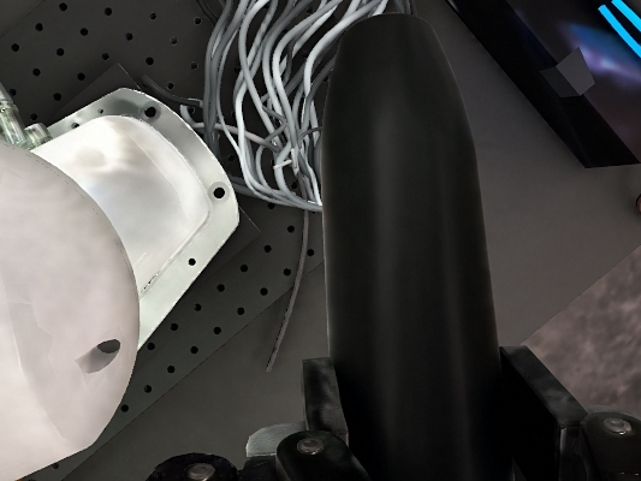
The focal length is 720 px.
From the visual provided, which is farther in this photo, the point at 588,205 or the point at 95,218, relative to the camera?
the point at 588,205

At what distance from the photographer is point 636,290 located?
1536 mm

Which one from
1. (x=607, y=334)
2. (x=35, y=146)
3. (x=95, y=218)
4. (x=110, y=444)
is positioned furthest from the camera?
(x=607, y=334)

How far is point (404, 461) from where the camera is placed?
0.144 metres

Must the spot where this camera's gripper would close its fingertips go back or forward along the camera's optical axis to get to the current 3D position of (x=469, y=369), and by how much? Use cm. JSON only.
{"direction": "back", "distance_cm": 2.1}

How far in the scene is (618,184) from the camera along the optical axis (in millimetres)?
629

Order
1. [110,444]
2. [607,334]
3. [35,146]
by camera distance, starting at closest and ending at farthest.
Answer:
[35,146] → [110,444] → [607,334]

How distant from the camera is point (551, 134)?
0.622 meters

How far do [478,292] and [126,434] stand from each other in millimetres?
521

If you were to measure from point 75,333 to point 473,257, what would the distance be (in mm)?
106

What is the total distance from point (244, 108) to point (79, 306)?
0.414 meters

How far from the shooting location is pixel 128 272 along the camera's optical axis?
22.1 centimetres

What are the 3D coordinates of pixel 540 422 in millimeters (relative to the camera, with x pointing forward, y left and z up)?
(142, -43, -36)

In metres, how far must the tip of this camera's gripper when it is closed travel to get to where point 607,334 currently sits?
1.493

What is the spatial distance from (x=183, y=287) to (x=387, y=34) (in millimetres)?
400

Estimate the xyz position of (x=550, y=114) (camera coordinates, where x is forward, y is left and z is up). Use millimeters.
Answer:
(602, -190, 104)

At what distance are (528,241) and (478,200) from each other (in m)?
0.481

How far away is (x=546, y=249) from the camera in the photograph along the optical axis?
2.062 feet

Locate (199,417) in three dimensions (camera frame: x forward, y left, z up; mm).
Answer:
(616, 105, -153)

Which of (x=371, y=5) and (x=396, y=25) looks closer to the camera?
(x=396, y=25)

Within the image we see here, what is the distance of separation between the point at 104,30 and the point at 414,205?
48.8cm

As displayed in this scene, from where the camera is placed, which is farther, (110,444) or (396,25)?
(110,444)

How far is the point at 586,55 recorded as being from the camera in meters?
0.526

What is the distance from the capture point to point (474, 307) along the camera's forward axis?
0.510 ft

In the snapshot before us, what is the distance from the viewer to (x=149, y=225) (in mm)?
470

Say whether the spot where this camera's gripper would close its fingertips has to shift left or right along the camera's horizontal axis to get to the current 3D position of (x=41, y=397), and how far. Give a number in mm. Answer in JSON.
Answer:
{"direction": "left", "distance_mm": 93}

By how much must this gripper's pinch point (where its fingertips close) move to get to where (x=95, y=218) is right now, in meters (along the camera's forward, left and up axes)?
(0.043, 0.089, 0.042)
